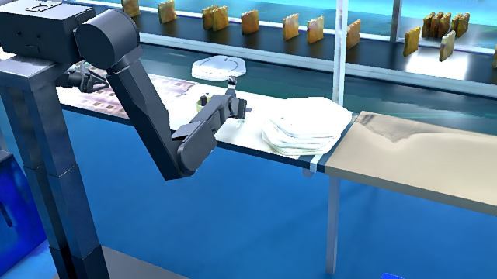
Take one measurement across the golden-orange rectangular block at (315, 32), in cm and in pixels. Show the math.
True span ≈ 11.3 cm
Edges: (315, 18), (315, 41)
Span in the image = 41 − 18 = 23 px
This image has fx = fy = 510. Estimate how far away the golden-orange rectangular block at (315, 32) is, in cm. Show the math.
Depth = focal length × true span / span in the image = 510 × 11.3 / 23 = 250.6 cm
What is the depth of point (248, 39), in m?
2.607
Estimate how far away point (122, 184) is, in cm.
290.7
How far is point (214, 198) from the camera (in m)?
2.754
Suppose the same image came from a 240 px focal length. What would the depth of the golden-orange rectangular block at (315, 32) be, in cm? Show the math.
Depth = focal length × true span / span in the image = 240 × 11.3 / 23 = 117.9 cm
